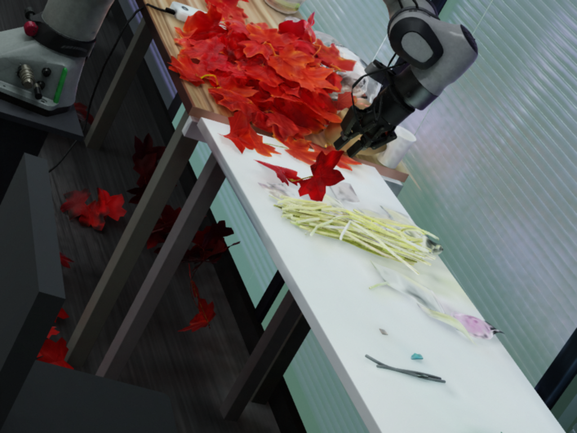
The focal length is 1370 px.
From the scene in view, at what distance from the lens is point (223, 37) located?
3327 millimetres

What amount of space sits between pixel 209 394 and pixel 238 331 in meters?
0.376

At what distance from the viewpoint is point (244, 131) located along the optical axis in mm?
2980

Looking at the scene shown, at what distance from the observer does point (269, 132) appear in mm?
3116

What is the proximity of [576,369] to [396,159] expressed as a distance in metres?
0.815

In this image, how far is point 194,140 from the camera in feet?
10.143

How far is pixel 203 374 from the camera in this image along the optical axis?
359.9 cm

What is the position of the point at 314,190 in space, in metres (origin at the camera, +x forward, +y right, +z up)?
(2.891, 0.054, 0.054)

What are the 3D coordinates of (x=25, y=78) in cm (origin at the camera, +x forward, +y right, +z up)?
(254.4, -49.1, 25.8)

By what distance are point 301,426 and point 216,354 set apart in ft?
1.163

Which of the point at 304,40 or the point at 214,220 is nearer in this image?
the point at 304,40

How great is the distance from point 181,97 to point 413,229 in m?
0.633

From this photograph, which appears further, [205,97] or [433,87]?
[205,97]

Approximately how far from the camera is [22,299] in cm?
198.6

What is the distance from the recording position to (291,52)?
3318mm

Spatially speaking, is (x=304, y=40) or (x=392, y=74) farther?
(x=304, y=40)

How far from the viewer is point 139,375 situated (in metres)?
3.453

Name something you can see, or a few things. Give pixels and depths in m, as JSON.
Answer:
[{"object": "maple leaf", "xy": [276, 120], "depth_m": 3.154}, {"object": "red maple leaves", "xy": [97, 216], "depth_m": 3.987}, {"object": "red garland", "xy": [213, 243], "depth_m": 3.975}]
